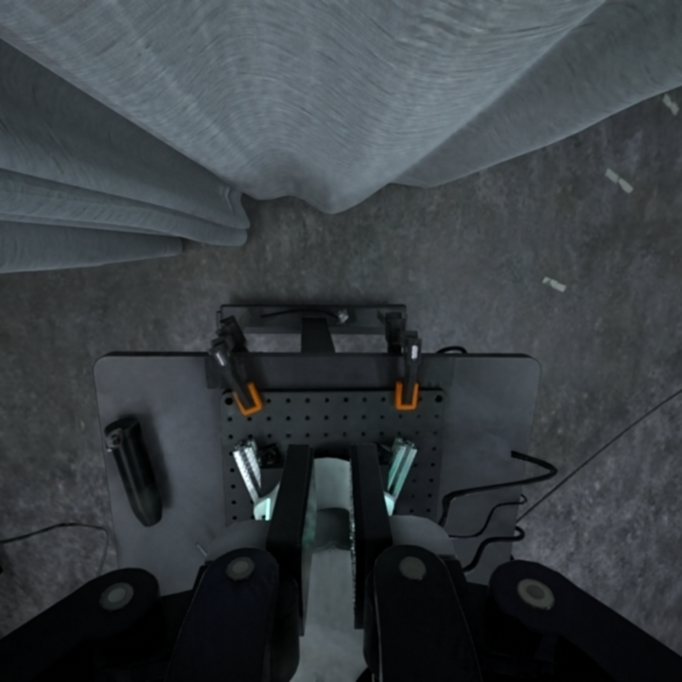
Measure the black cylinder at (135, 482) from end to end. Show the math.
True span ≈ 15.2 cm
Opposite edges: (117, 419), (149, 526)
Span in pixels = √((149 - 117)² + (526 - 419)²) = 112 px
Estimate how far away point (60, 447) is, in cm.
142.8
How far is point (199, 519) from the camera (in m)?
0.58
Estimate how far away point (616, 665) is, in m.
0.05
